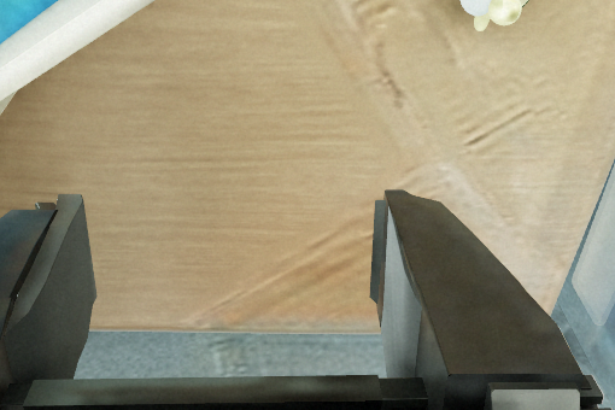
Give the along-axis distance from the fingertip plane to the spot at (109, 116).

0.137 metres

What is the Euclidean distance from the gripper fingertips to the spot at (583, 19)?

0.182 metres

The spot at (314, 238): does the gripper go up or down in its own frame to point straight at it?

down

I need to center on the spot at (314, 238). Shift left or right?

right

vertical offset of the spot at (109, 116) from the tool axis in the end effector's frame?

down: 0.031 metres

